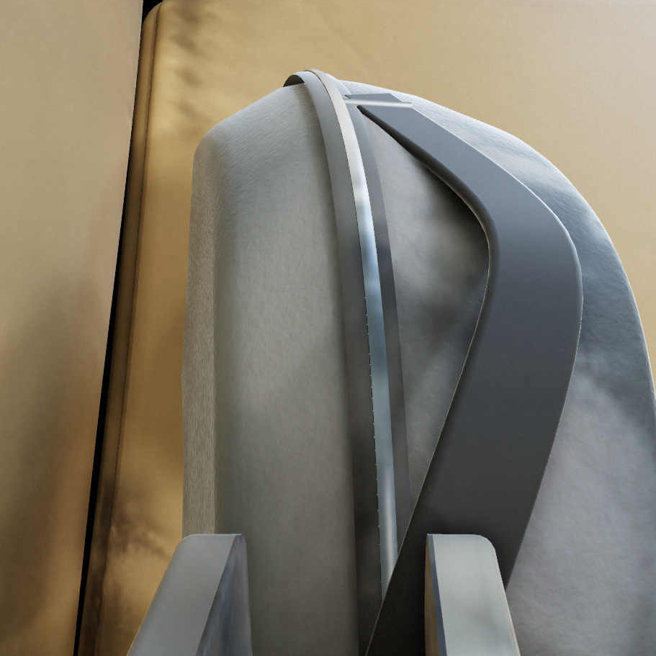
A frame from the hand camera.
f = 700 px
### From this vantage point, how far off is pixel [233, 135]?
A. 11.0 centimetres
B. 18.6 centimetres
B. 18.6 centimetres

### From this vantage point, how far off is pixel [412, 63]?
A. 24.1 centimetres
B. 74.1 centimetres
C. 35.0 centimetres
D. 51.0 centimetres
C. 35.0 centimetres

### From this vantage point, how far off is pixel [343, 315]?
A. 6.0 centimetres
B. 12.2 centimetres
B. 12.2 centimetres

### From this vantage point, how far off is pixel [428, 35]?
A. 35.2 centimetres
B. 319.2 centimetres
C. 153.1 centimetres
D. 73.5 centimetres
A. 35.2 centimetres

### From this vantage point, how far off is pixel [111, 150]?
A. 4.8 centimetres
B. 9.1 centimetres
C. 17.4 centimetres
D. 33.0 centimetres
D. 33.0 centimetres

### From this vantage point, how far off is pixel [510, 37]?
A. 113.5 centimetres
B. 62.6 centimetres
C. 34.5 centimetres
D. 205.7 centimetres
C. 34.5 centimetres

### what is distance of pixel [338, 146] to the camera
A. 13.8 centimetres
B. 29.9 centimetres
A. 13.8 centimetres

